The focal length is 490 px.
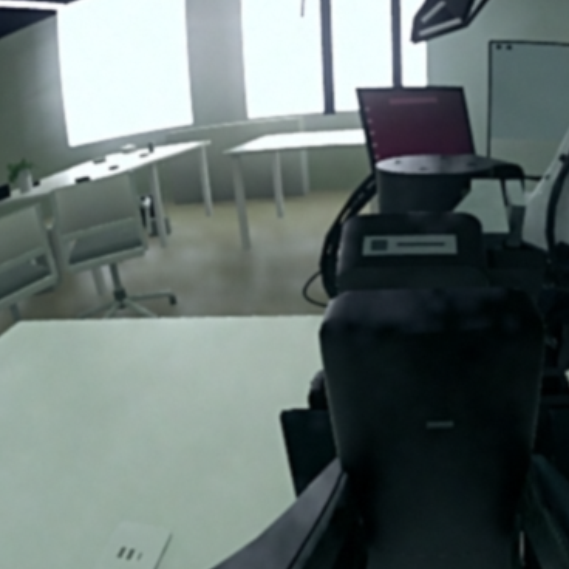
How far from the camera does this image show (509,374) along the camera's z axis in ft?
0.21

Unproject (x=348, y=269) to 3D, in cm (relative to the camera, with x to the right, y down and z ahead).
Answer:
(1.7, -0.4, 12.9)

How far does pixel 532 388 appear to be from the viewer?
0.07 metres

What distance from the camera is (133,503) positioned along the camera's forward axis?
44.6 cm

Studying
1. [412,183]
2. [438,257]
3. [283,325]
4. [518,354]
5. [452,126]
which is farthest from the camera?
[452,126]

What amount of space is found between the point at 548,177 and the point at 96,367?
2.191 ft

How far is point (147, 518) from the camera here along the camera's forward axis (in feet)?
1.39

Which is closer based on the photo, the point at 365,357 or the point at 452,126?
the point at 365,357

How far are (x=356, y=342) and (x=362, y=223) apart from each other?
0.244 ft

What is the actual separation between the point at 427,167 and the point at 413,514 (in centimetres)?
17.0

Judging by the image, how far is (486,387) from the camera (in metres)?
0.07

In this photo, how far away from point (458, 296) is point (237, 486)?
0.43 meters

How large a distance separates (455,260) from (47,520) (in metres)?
0.49

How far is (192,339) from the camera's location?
2.492 feet

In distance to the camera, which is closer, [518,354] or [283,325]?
[518,354]

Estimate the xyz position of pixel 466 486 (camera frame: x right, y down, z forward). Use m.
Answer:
(0.030, 0.035, 0.075)

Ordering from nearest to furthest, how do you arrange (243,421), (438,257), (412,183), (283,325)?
(438,257) < (412,183) < (243,421) < (283,325)

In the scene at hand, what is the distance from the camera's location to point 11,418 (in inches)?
24.27

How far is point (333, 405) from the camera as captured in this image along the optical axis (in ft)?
0.26

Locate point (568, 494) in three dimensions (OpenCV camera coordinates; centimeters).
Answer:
(4.4, 3.4, 6.4)

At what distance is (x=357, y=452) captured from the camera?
79 millimetres

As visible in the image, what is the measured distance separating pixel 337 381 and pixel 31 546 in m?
0.48

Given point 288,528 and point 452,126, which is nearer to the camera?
point 288,528
